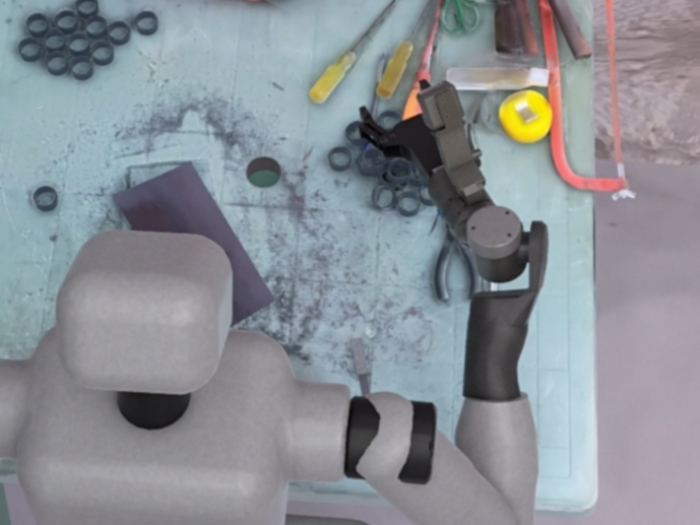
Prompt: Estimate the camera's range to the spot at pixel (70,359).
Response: 1.96m

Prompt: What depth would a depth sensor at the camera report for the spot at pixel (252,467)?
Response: 2.09m

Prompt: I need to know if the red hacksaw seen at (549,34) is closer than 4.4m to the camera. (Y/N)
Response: Y

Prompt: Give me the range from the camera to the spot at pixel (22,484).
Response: 2.11m

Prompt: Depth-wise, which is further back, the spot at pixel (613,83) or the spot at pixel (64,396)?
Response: the spot at pixel (613,83)

